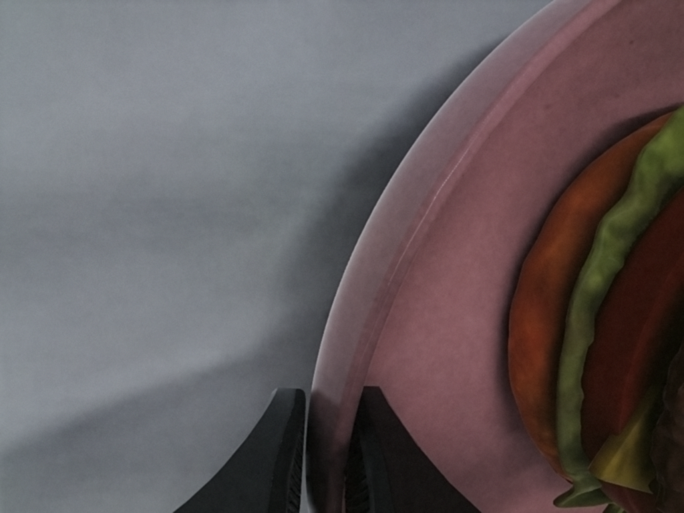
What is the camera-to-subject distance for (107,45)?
121 mm

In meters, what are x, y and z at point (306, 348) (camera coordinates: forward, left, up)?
(0.167, 0.010, -0.025)

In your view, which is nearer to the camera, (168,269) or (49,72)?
(49,72)

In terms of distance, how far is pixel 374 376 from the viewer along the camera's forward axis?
5.42 inches

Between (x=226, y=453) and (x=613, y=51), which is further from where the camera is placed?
(x=226, y=453)

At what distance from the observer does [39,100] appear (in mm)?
119

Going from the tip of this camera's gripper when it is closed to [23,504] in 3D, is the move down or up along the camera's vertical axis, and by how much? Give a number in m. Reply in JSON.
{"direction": "down", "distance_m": 0.024}

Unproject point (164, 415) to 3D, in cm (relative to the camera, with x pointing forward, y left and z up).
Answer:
(15.3, 4.5, -4.0)

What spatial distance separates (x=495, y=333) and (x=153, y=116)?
96 millimetres

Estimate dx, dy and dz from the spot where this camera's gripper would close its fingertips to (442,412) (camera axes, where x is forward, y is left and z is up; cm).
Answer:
(2.9, -2.9, -0.4)

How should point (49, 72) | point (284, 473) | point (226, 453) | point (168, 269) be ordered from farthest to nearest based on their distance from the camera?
point (226, 453) > point (168, 269) > point (49, 72) > point (284, 473)

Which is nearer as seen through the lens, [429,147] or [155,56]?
[429,147]

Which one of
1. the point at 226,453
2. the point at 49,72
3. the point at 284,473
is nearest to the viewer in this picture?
the point at 284,473

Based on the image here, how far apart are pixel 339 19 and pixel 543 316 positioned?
0.084 meters

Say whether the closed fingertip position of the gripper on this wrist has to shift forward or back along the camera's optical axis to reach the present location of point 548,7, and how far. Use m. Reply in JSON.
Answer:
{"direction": "back", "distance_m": 0.018}

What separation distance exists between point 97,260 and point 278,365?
56mm

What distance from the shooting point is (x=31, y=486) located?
142mm

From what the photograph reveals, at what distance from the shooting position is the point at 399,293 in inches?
5.26

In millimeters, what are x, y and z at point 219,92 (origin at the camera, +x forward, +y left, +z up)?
(135, 27, 37)

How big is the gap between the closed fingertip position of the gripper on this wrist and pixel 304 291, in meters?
0.046

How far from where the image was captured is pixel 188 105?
13.2 cm

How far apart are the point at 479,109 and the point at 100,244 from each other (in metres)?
0.086

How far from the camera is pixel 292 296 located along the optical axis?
0.160 metres

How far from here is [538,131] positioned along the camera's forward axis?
13.8 cm

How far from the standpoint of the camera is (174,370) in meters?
0.150

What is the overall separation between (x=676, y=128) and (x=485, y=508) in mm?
114

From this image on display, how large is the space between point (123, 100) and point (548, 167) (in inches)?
3.80
